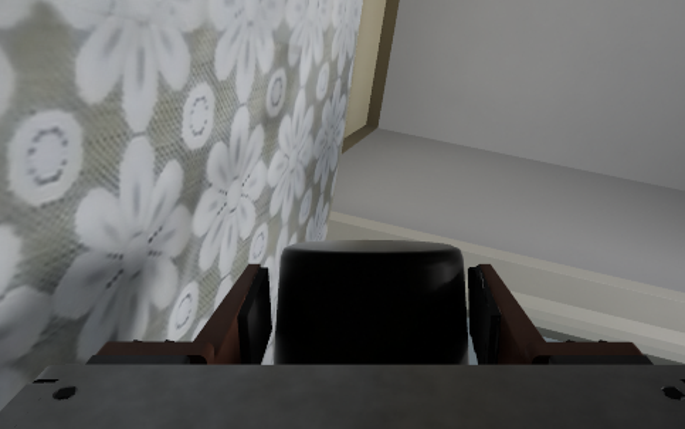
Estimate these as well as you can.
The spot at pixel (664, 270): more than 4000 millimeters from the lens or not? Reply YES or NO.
NO
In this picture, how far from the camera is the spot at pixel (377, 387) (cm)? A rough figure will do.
11
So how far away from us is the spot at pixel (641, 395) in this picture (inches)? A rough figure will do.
4
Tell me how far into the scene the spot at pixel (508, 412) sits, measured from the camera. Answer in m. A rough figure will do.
0.11
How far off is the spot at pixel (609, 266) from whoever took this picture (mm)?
1792
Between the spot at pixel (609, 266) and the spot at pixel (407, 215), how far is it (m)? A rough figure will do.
0.69
